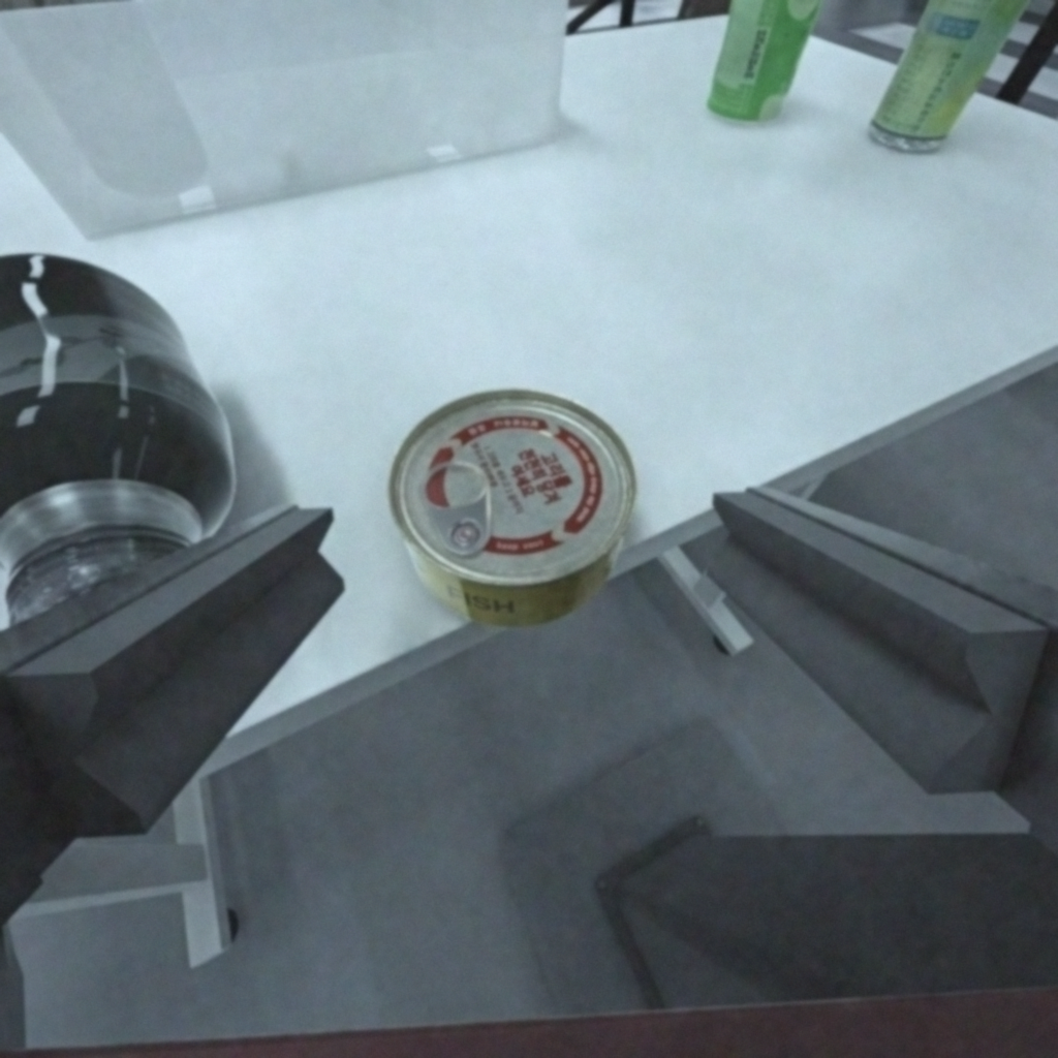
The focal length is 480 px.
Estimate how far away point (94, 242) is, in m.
0.277
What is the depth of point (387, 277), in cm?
26.1
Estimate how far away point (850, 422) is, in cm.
20.5
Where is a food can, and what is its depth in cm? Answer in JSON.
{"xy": [549, 464], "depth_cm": 15.2}
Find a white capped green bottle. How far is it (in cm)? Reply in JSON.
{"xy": [919, 100], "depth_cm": 33.9}
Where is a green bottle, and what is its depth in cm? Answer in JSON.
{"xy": [748, 43], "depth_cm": 35.0}
